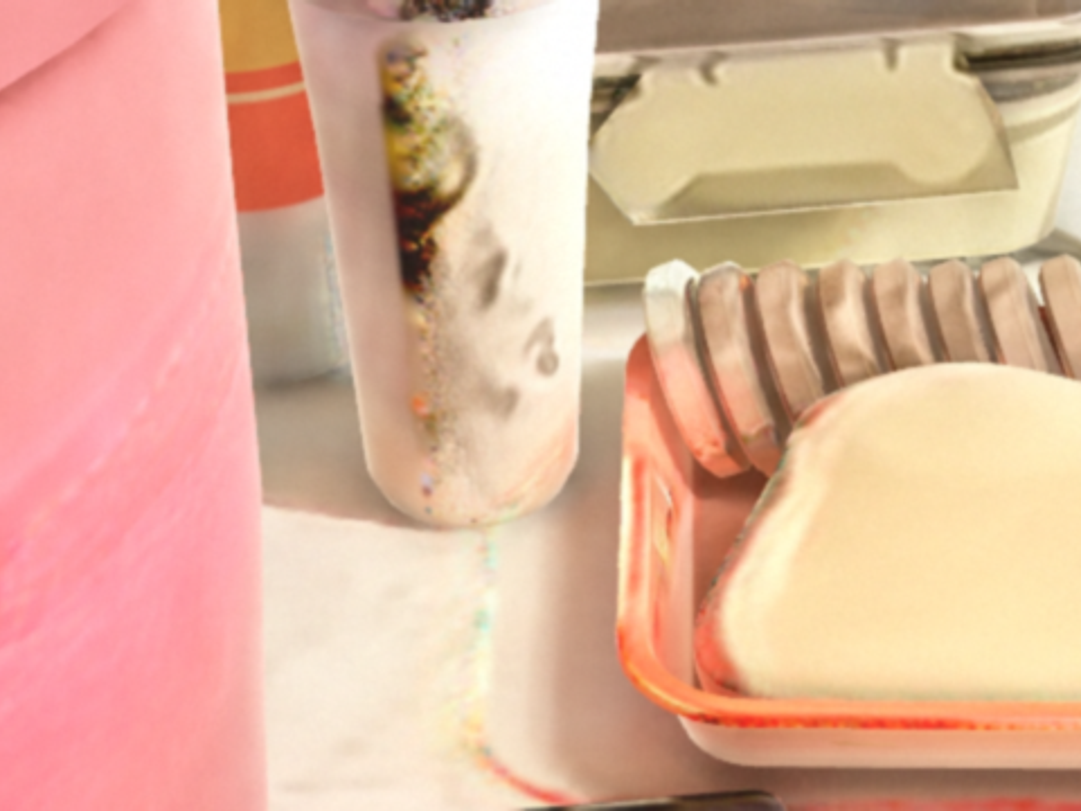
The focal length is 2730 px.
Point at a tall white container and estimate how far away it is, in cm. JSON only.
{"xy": [476, 188], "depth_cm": 67.0}
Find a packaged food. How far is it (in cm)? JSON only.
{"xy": [886, 435], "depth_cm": 68.7}
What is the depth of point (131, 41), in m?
0.414
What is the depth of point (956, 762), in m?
0.651
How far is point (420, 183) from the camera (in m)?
0.669
